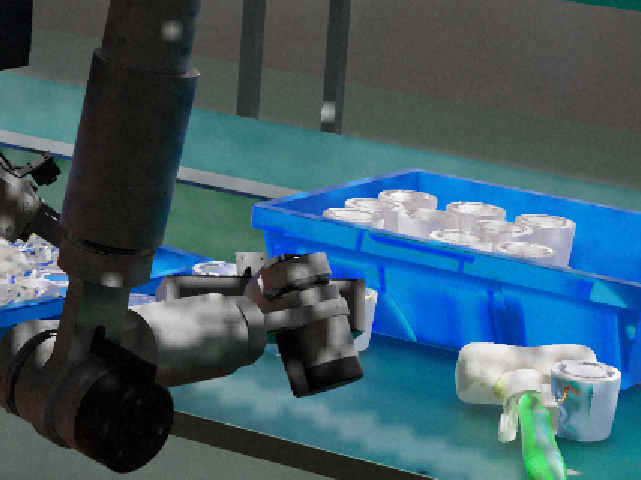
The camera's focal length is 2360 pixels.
[request] Range to point (574, 272) in meters? Answer in JSON.
[reply] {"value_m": 2.08}
[request] Range to the fan housing at (575, 389) in meters? Answer in JSON.
[reply] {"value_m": 1.97}
[request] Range to point (284, 315) in meters? Answer in JSON.
[reply] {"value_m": 1.69}
[request] Range to point (155, 210) in meters? Answer in JSON.
[reply] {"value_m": 1.45}
